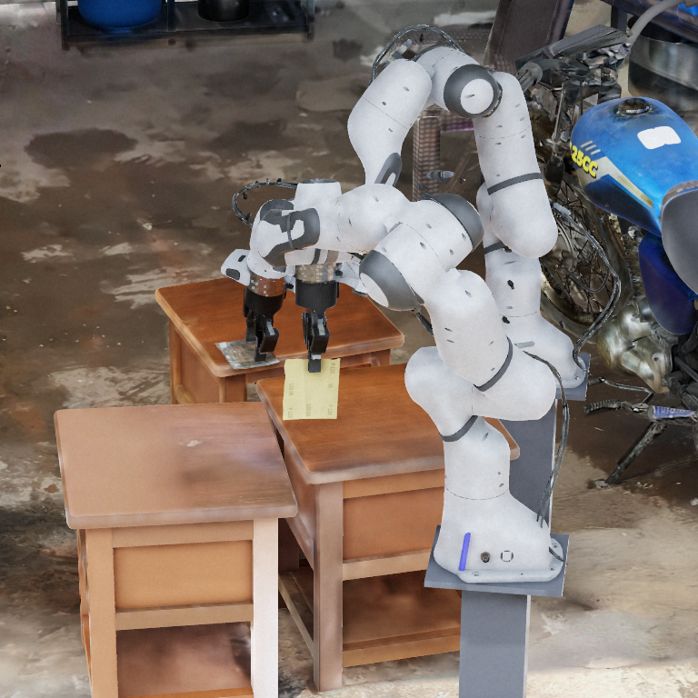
viewer distance to the point at x=131, y=659 - 14.6 ft.
camera depth of the yellow sandpaper sheet near x=322, y=401 - 14.3 ft.
the brown wooden stool near x=190, y=482 z-depth - 13.9 ft.
